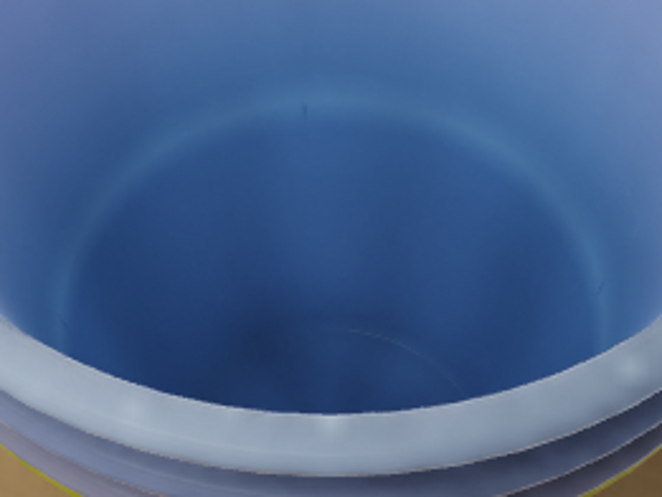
What is the depth value of pixel (x=452, y=39)?
A. 5.8 centimetres
B. 11.9 centimetres
C. 24.3 centimetres
B

How much is the distance from pixel (x=211, y=196) to pixel (x=54, y=1)?
A. 7.7 centimetres
B. 2.4 centimetres
C. 5.3 centimetres
D. 3.6 centimetres
D

I want to know how far pixel (x=452, y=39) is from pixel (x=128, y=366).
A. 11.3 centimetres
B. 5.3 centimetres
C. 51.4 centimetres
D. 24.1 centimetres
B

